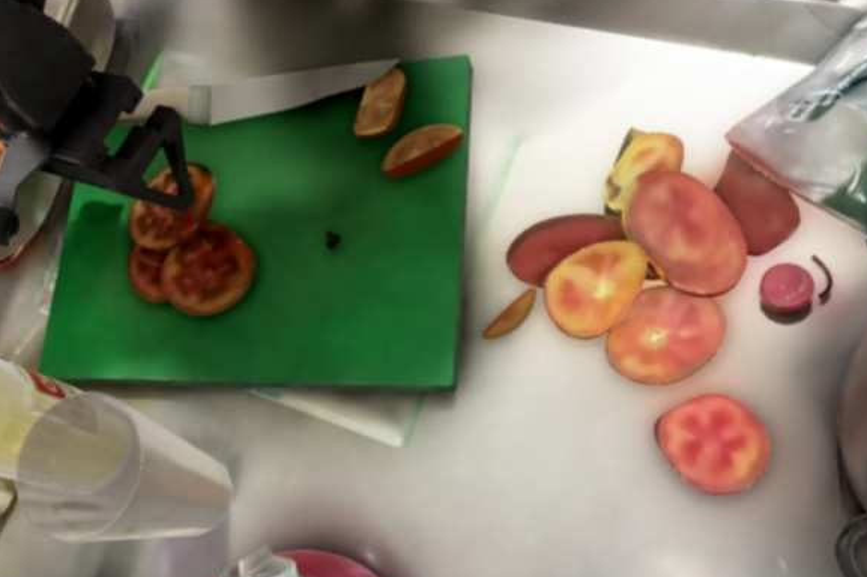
1. Not the length, the width: how wide is the clear glass at (x=77, y=489), in cm?
8.3 centimeters
2. Hey, how wide's the tomato slice at (x=670, y=340), in cm?
5.7 centimeters
3. What is the true length of the clear glass at (x=77, y=489), not its size in pixels, in cm?
13.4 centimeters
4. What distance is the tomato slice at (x=670, y=340) from the camera at, in cm?
54.5 centimeters
